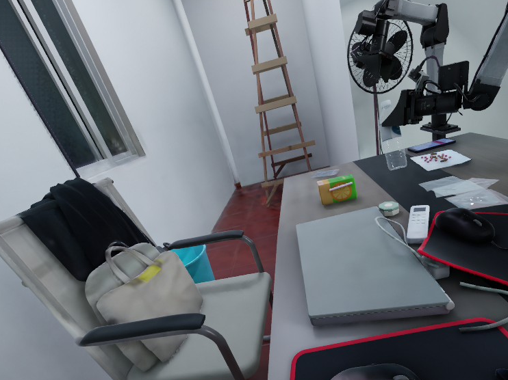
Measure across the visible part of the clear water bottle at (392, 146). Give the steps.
True span ~ 20.7 cm
Edge pixels: (384, 107), (398, 168)
Span in pixels = sqrt((398 - 384)**2 + (168 - 107)**2) = 63 px
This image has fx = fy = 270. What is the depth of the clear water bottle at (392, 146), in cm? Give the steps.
Depth = focal length * true span / span in pixels = 270 * 20.7 / 63 = 88.7 cm
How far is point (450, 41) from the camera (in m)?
1.806
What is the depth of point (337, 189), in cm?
78.9
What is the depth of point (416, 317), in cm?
38.1
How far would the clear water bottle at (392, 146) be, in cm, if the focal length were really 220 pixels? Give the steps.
Depth = focal length * true span / span in pixels = 220 * 20.7 / 63 = 72.3 cm
